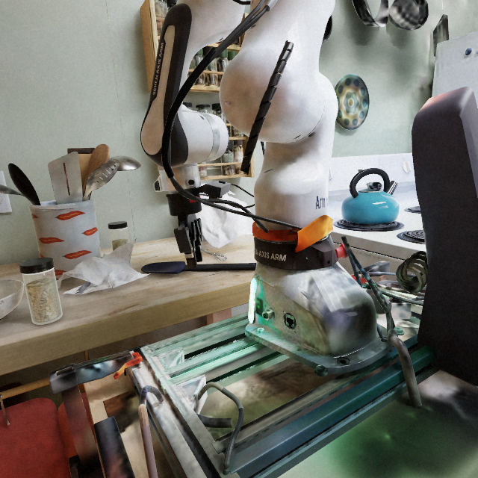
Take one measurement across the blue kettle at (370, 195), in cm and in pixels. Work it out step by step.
Physical size ≈ 20.4 cm
Edge pixels: (370, 168), (370, 223)
Apparent size = 223 − 168 = 55 px
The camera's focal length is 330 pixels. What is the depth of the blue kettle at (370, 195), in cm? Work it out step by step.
Depth = focal length × physical size ÷ apparent size = 330 × 20.4 ÷ 55 = 122.4 cm
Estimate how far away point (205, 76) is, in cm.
105.6
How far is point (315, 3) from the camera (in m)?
0.391
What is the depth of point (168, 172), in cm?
35.8
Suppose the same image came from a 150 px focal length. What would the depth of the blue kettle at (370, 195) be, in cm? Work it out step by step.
Depth = focal length × physical size ÷ apparent size = 150 × 20.4 ÷ 55 = 55.6 cm
